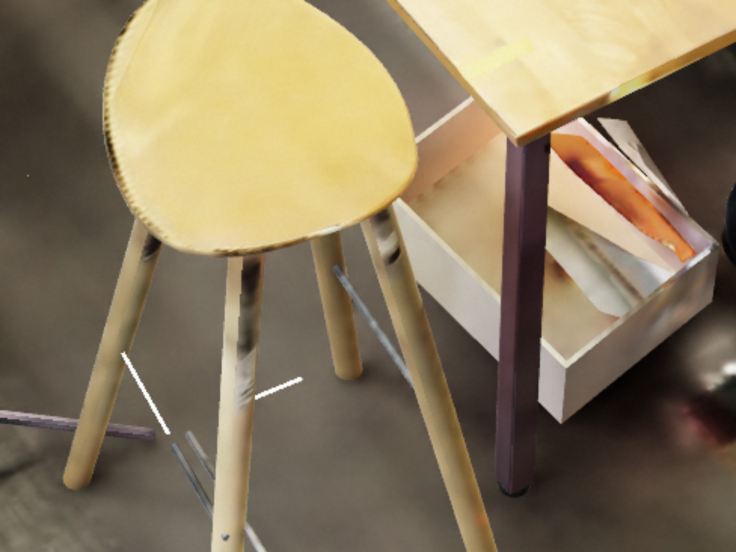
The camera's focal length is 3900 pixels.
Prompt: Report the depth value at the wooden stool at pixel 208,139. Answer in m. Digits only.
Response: 4.45

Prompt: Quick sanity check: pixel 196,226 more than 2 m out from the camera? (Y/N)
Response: Y.

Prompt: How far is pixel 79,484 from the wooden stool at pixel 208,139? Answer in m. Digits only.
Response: 0.82

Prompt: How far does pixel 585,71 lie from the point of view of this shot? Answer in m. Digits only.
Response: 4.54

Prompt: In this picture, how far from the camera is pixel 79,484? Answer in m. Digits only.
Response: 5.12

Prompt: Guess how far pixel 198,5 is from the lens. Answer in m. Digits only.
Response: 4.54

